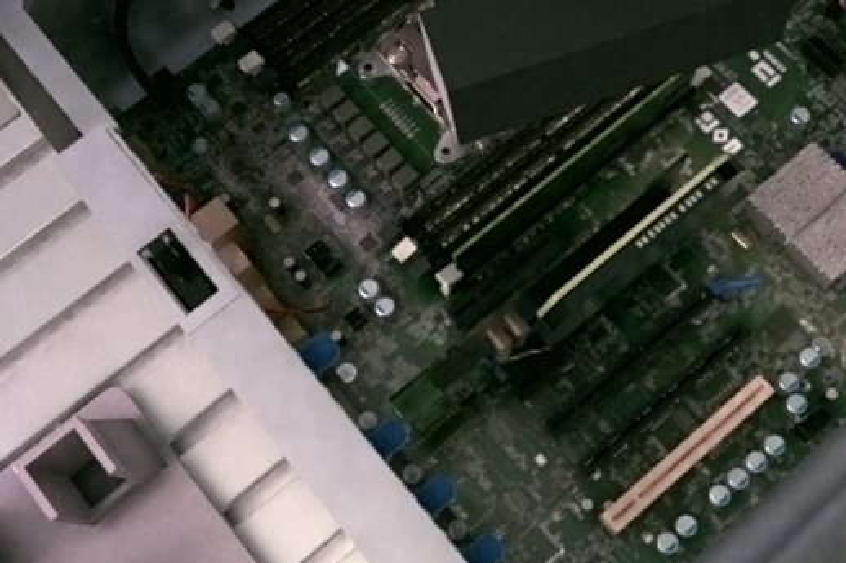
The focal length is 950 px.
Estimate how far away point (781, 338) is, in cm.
39.5
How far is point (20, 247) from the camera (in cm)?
44.4
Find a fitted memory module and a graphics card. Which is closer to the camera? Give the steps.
Fitted memory module: at (543, 191), depth ~ 38.8 cm
Graphics card: at (613, 245), depth ~ 33.6 cm
Comparison: 33.6 < 38.8
Closer to the camera: graphics card
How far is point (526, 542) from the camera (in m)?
0.376
